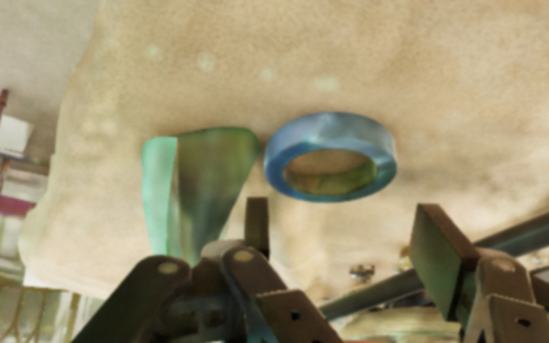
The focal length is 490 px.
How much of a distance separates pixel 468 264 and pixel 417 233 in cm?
3.3

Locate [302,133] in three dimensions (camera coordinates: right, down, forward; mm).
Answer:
(21, -29, 372)

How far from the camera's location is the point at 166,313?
0.113 metres

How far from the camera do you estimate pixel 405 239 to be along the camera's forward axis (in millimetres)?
593

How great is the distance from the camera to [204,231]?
1.178 feet

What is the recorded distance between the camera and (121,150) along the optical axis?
423mm

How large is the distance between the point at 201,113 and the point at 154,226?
95 millimetres

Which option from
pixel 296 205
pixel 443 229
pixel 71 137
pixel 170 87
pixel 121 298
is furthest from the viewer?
pixel 296 205

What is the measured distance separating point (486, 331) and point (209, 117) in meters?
0.308

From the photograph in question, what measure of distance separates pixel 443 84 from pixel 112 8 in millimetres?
226

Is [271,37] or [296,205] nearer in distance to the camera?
[271,37]

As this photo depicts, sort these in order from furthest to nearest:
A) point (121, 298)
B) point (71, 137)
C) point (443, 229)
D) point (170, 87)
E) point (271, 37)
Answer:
1. point (71, 137)
2. point (170, 87)
3. point (271, 37)
4. point (443, 229)
5. point (121, 298)

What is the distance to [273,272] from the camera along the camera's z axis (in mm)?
115

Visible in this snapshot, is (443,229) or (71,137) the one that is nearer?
(443,229)

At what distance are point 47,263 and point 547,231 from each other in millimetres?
671

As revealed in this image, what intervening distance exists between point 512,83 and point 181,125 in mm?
243

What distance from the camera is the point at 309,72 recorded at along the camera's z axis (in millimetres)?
339

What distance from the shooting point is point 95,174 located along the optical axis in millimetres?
458

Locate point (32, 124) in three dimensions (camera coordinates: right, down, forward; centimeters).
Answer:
(-89.3, -17.4, 174.5)

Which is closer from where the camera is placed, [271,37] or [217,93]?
[271,37]

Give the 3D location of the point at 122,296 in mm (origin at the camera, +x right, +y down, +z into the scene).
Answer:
(-33, 27, 102)

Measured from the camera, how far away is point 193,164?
0.385m

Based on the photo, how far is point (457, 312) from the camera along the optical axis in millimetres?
137
